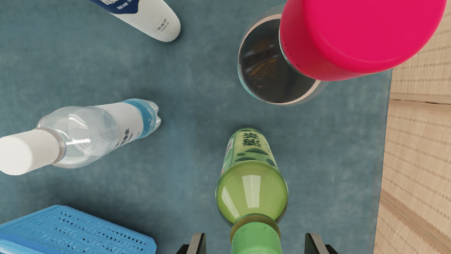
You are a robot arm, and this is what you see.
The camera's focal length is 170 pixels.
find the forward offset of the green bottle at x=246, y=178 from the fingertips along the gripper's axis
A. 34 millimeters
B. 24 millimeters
A. 34 millimeters

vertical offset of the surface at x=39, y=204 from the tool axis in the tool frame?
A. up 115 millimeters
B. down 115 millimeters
B. down 115 millimeters

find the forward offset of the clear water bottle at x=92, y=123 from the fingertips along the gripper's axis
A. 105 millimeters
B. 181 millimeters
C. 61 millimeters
C. 61 millimeters

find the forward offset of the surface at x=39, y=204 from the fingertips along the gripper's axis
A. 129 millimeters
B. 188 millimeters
B. 188 millimeters

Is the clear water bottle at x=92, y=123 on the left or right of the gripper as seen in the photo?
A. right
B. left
B. left

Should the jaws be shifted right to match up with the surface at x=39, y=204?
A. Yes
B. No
B. No

